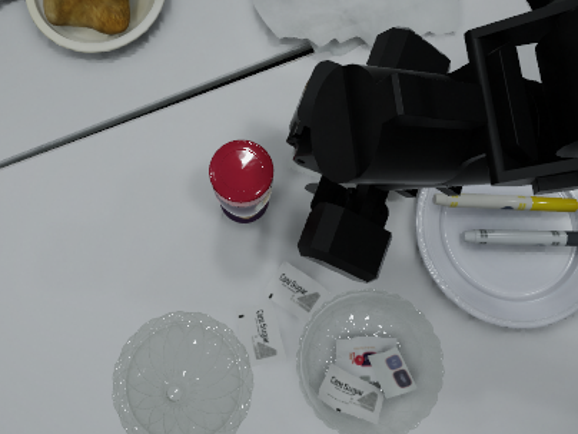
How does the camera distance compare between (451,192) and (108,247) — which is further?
(108,247)

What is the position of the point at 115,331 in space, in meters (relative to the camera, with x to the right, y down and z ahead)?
(-0.165, 0.108, 0.472)

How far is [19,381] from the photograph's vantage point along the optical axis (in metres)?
0.459

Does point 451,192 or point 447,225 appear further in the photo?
point 447,225

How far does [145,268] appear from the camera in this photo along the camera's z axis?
0.483 meters

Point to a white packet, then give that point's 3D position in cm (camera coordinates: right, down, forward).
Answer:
(349, 361), at (5.5, 13.3, 47.6)

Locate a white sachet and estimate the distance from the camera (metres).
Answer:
[259,347], 0.477 metres

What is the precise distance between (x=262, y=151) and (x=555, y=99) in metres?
0.207

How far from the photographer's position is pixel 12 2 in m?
0.516

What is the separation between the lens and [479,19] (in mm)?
547

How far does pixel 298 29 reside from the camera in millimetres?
510

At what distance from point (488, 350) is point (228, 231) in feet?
0.889

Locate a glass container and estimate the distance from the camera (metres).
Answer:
(359, 317), 0.483 metres

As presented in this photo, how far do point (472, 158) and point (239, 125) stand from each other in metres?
0.305

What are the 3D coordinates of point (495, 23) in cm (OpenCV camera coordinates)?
(9.6, -9.0, 24.1)

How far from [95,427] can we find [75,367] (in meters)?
0.057

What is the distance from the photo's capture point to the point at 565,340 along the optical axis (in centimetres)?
50.0

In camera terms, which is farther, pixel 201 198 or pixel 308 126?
pixel 201 198

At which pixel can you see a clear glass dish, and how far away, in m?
(165, 378), 0.434 m

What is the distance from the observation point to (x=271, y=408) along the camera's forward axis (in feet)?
1.547

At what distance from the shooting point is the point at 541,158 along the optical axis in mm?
269
